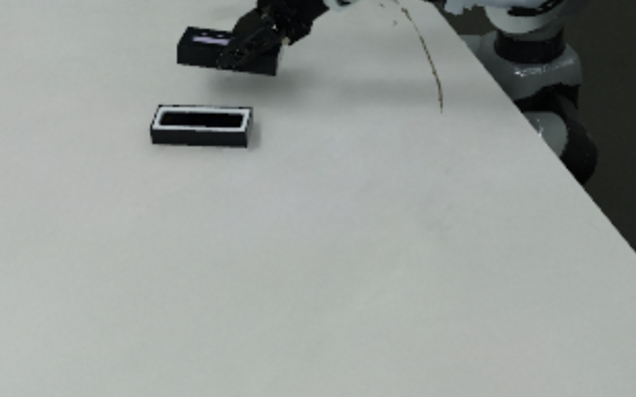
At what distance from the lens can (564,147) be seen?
1269 mm

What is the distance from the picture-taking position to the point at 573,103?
4.387 feet

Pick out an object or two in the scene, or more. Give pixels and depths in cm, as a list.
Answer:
- black box lid (198, 44): 109.7 cm

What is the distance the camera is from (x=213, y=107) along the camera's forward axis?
1087 mm

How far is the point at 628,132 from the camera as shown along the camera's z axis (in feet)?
7.80

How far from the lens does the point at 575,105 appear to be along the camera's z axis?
1.35m

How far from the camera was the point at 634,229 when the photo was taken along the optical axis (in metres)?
2.11

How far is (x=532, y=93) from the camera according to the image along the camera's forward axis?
1.32 meters

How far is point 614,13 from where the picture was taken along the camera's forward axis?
282.0 cm
